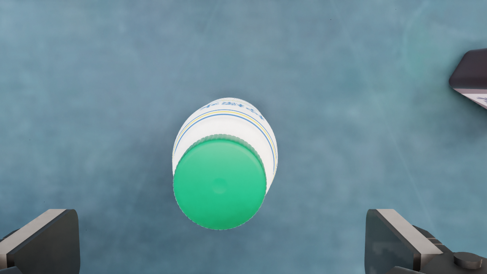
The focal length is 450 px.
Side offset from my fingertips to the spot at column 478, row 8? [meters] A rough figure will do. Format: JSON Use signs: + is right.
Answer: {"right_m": 0.20}
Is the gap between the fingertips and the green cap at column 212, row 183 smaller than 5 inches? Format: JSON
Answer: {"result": true}
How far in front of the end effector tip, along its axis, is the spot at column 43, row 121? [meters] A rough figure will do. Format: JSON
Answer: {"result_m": 0.25}
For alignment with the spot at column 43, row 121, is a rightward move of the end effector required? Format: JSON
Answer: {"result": false}
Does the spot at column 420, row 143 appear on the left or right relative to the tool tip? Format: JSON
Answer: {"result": "right"}
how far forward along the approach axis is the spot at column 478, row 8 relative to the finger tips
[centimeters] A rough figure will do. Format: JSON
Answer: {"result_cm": 25}
